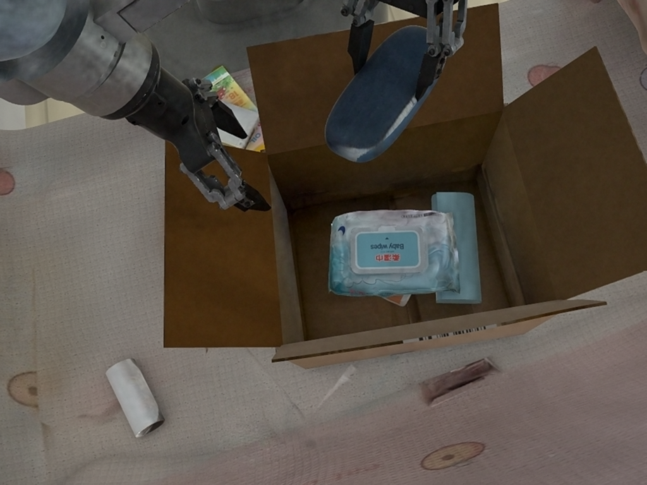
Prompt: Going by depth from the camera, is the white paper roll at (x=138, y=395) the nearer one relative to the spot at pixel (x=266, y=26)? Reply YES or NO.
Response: YES

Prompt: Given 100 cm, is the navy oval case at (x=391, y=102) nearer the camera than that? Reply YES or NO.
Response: YES

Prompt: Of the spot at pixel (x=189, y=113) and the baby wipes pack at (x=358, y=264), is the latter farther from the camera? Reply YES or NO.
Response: YES

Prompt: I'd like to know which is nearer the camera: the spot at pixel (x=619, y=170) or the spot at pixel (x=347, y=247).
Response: the spot at pixel (x=619, y=170)

